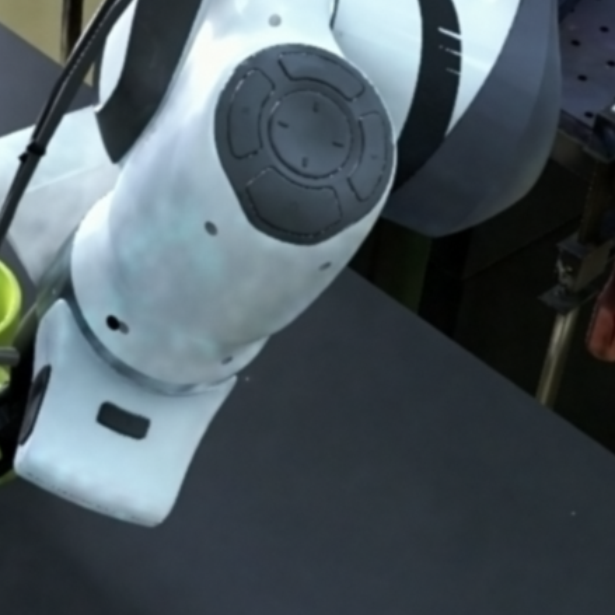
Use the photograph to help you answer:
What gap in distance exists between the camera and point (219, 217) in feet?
2.350

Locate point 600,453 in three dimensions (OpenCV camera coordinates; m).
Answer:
(0.158, 0.079, 1.131)

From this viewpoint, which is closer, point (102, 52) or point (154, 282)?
point (154, 282)

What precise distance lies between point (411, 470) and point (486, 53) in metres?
0.345

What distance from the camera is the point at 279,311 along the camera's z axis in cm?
75.8

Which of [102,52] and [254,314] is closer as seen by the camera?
[254,314]

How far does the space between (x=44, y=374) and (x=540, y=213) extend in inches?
37.31

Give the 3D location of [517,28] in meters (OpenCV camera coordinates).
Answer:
(0.083, -0.110, 0.822)

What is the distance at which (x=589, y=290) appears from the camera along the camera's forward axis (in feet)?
4.384

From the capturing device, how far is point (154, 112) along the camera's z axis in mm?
767

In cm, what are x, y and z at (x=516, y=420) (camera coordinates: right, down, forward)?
(11.4, 6.2, 114.3)

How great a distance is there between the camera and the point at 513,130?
81.0 cm

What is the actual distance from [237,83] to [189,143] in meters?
0.027

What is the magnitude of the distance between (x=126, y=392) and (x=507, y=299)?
3.185 feet

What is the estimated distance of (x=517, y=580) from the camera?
1.049 m

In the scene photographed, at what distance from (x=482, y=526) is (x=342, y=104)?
401mm

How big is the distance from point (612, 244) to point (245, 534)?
0.398m

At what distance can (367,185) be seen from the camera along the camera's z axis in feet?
2.385

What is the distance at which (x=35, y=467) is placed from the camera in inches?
31.49

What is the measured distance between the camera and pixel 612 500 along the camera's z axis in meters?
1.103
